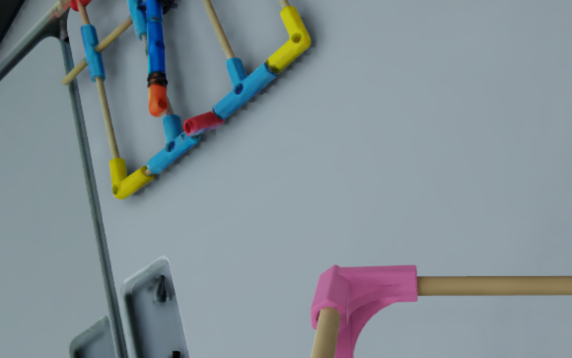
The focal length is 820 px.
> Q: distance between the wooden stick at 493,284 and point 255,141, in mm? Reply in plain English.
Straight line: 269mm.
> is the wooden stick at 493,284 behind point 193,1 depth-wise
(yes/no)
No
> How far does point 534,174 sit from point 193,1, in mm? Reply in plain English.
approx 263mm
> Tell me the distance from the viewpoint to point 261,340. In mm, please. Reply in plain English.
Its depth is about 415mm.
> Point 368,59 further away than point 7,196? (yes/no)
No
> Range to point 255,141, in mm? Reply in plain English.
About 452mm.
